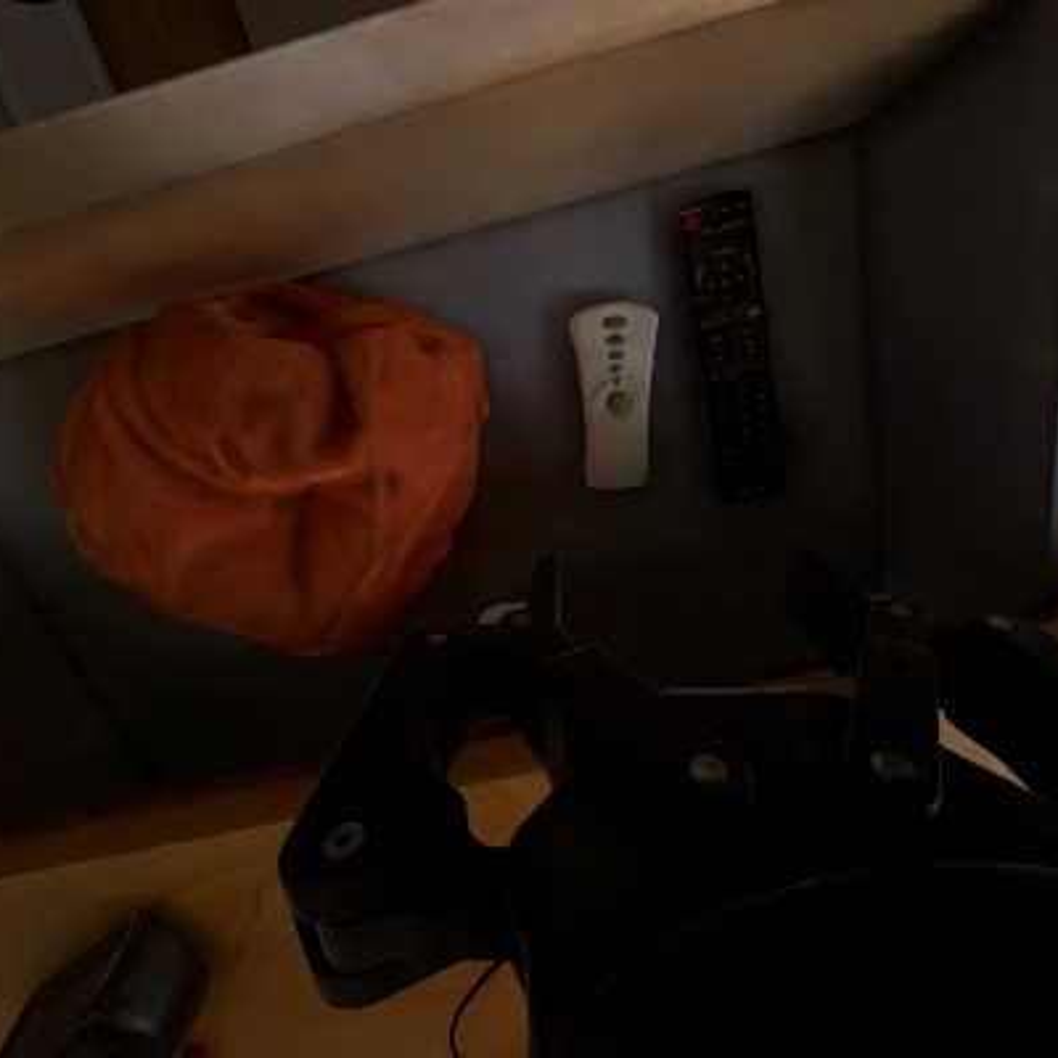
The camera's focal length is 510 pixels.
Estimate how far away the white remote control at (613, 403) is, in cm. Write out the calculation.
Real size ≈ 13.0 cm
Endpoints: (613, 301), (613, 489)
Size in the image = 489 - 301 = 188 px
Depth = focal length * real size / size in the image = 510 * 13.0 / 188 = 35.3 cm
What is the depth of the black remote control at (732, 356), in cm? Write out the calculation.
Real size ≈ 20.7 cm
Endpoints: (713, 196), (751, 502)
Size in the image = sqrt((751 - 713)^2 + (502 - 196)^2) = 308 px
Depth = focal length * real size / size in the image = 510 * 20.7 / 308 = 34.3 cm
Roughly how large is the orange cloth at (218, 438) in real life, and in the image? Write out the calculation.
Real size ≈ 24.4 cm
Endpoints: (77, 393), (462, 516)
Size in the image = sqrt((462 - 77)^2 + (516 - 393)^2) = 404 px
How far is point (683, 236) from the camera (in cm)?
33.5
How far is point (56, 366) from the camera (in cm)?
38.0
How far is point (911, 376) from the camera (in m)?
0.34
